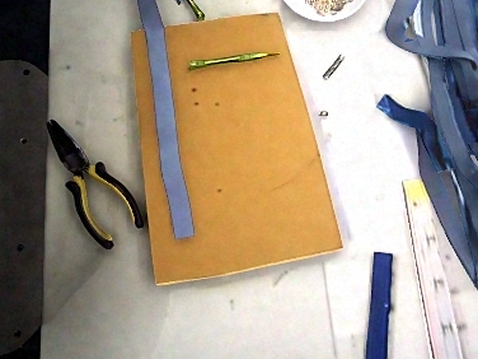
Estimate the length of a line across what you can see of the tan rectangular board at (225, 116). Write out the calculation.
Actual span ≈ 28.2 cm
Edge pixels: (210, 19), (250, 269)
Span in pixels = √((250 − 210)² + (269 − 19)²) = 253 px
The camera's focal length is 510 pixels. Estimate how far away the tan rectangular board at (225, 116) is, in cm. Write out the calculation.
Distance = focal length × actual span / span in pixels = 510 × 28.2 / 253 = 56.8 cm
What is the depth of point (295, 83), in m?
0.570
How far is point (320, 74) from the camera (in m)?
0.597
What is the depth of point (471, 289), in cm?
52.6
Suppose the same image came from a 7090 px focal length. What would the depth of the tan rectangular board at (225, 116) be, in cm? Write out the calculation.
Distance = focal length × actual span / span in pixels = 7090 × 28.2 / 253 = 790.3 cm
